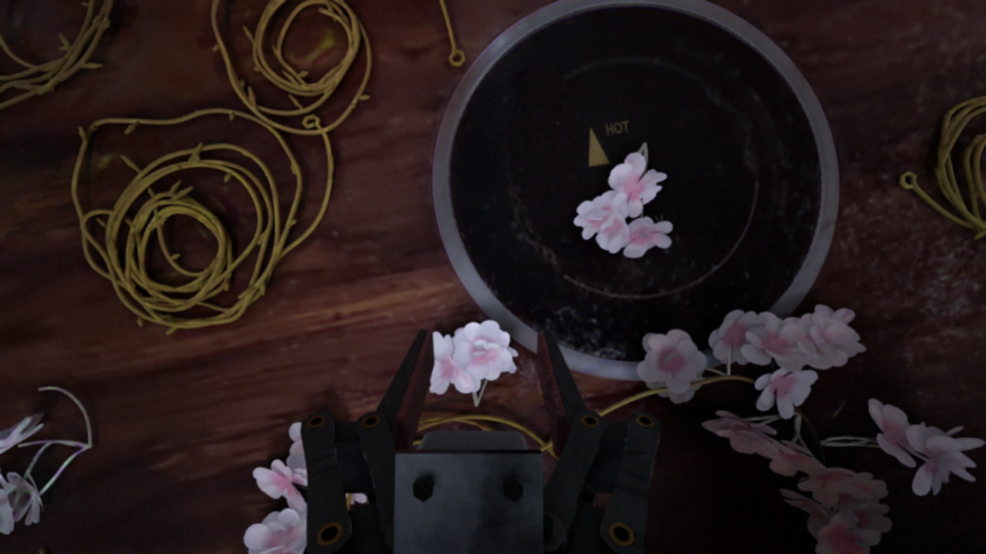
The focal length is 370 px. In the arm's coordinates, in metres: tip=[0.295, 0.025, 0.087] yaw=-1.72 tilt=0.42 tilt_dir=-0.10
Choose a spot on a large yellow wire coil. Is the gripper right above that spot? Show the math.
Large yellow wire coil: pixel (141, 221)
Going straight down, the gripper lands at: (488, 337)
Gap right in the image: about -0.271 m
Gap up in the image: about 0.088 m
Image right, in the arm's axes = (cos(yaw), sin(yaw)) = (cos(-1.72), sin(-1.72)) = (-0.149, -0.989)
Image up, in the arm's axes = (-sin(yaw), cos(yaw)) = (0.989, -0.149)
Move = gap right * image right + gap up * image up = -0.271 * (-0.149, -0.989) + 0.088 * (0.989, -0.149) = (0.127, 0.255) m
Goal = tip + move = (0.295, 0.025) + (0.127, 0.255) = (0.422, 0.280) m
Length of the move = sqrt(0.127^2 + 0.255^2) = 0.285 m
Lined up (within 0.02 m)? 0.285 >= 0.02, so no
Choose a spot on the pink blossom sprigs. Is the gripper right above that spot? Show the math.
Pink blossom sprigs: pixel (459, 365)
Going straight down, the gripper lands at: (488, 337)
Gap right in the image: about -0.020 m
Gap up in the image: about -0.018 m
Image right, in the arm's axes = (cos(yaw), sin(yaw)) = (cos(-1.72), sin(-1.72)) = (-0.149, -0.989)
Image up, in the arm's axes = (-sin(yaw), cos(yaw)) = (0.989, -0.149)
Move = gap right * image right + gap up * image up = -0.020 * (-0.149, -0.989) + (-0.018) * (0.989, -0.149) = (-0.015, 0.022) m
Goal = tip + move = (0.295, 0.025) + (-0.015, 0.022) = (0.280, 0.047) m
Length of the move = sqrt((-0.015)^2 + 0.022^2) = 0.027 m
Lined up (within 0.02 m)? 0.027 >= 0.02, so no
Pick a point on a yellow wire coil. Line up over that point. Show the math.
Yellow wire coil: pixel (327, 82)
Going straight down, the gripper lands at: (488, 337)
Gap right in the image: about -0.126 m
Gap up in the image: about 0.198 m
Image right, in the arm's axes = (cos(yaw), sin(yaw)) = (cos(-1.72), sin(-1.72)) = (-0.149, -0.989)
Image up, in the arm's axes = (-sin(yaw), cos(yaw)) = (0.989, -0.149)
Move = gap right * image right + gap up * image up = -0.126 * (-0.149, -0.989) + 0.198 * (0.989, -0.149) = (0.215, 0.095) m
Goal = tip + move = (0.295, 0.025) + (0.215, 0.095) = (0.510, 0.120) m
Length of the move = sqrt(0.215^2 + 0.095^2) = 0.235 m
Lined up to begin with (within 0.02 m)? 0.235 >= 0.02, so no
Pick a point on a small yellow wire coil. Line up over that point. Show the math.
Small yellow wire coil: pixel (947, 175)
Going straight down, the gripper lands at: (488, 337)
Gap right in the image: about 0.345 m
Gap up in the image: about 0.122 m
Image right, in the arm's axes = (cos(yaw), sin(yaw)) = (cos(-1.72), sin(-1.72)) = (-0.149, -0.989)
Image up, in the arm's axes = (-sin(yaw), cos(yaw)) = (0.989, -0.149)
Move = gap right * image right + gap up * image up = 0.345 * (-0.149, -0.989) + 0.122 * (0.989, -0.149) = (0.069, -0.359) m
Goal = tip + move = (0.295, 0.025) + (0.069, -0.359) = (0.364, -0.334) m
Length of the move = sqrt(0.069^2 + (-0.359)^2) = 0.366 m
Lined up to begin with (within 0.02 m)? 0.366 >= 0.02, so no
